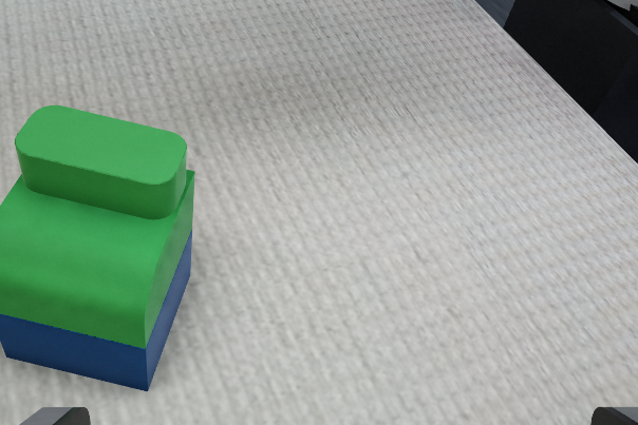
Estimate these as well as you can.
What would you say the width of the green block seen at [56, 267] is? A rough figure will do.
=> 7cm
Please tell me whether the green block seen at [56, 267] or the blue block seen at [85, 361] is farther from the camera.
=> The blue block
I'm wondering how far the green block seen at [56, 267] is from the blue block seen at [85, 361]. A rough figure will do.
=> 6cm
